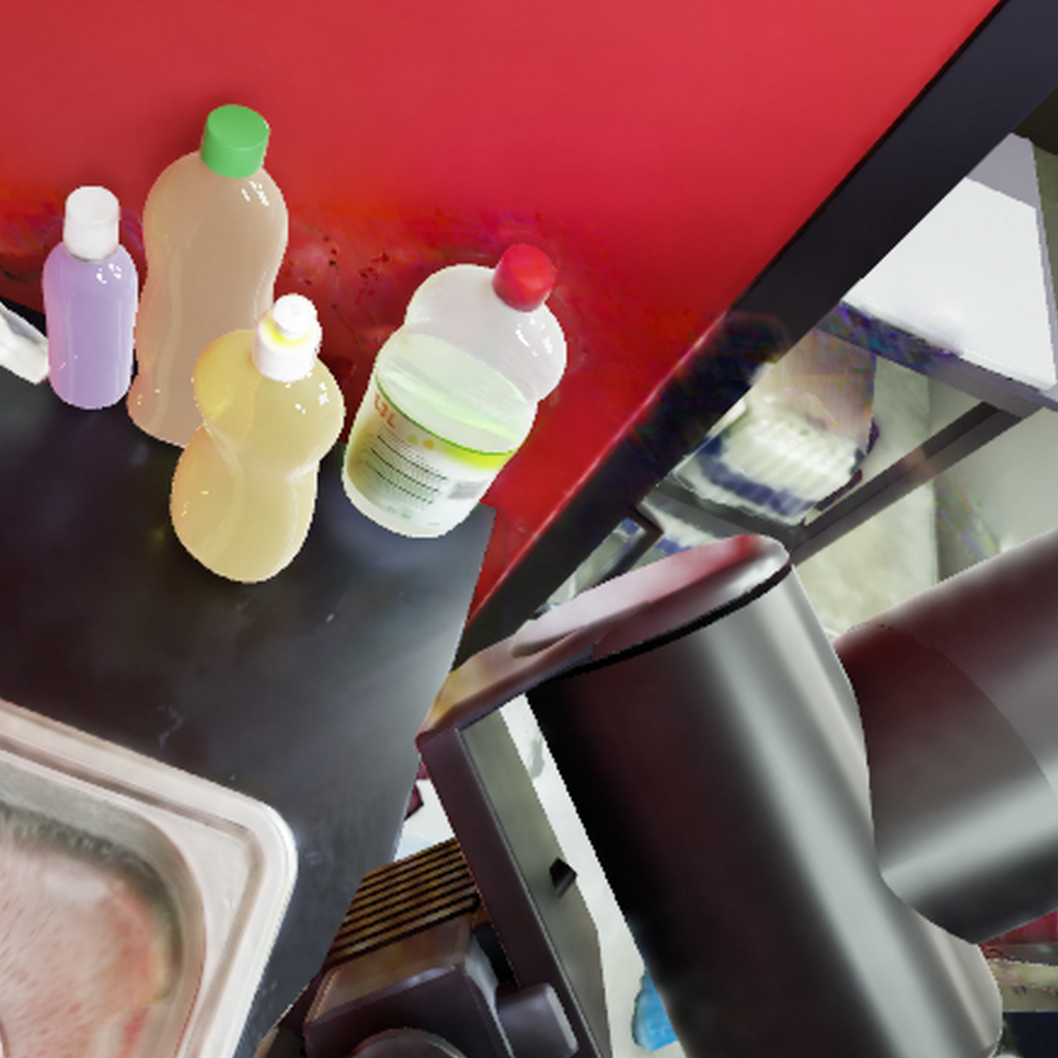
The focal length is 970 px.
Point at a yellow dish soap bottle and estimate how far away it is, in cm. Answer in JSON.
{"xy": [279, 439], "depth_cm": 49.5}
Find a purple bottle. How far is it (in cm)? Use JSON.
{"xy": [95, 332], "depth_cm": 60.9}
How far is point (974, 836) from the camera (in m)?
0.21
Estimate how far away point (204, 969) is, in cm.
53.2
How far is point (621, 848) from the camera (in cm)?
22.7
